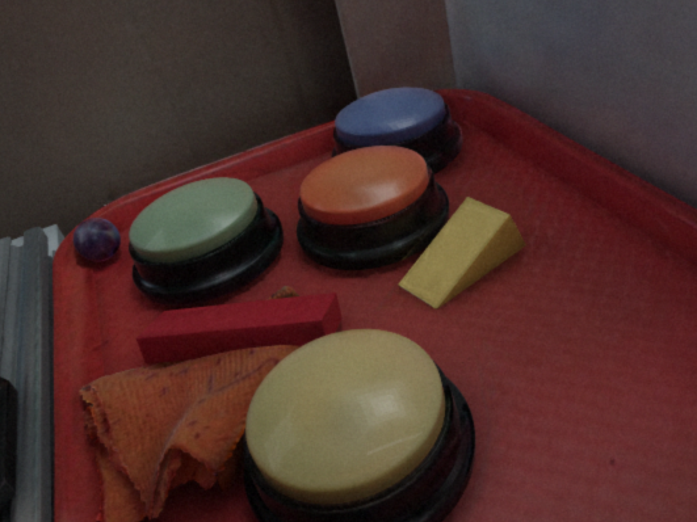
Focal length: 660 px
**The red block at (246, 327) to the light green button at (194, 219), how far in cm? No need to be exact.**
approx. 8 cm

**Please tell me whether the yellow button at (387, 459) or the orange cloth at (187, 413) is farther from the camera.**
the orange cloth

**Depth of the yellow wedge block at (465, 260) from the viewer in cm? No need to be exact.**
approx. 31 cm

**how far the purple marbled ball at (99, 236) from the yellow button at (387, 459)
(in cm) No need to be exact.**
approx. 26 cm

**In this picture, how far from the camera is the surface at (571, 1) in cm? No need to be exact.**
approx. 33 cm

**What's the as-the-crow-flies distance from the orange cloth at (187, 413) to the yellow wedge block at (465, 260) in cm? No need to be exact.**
approx. 14 cm

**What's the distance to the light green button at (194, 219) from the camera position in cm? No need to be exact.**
approx. 35 cm

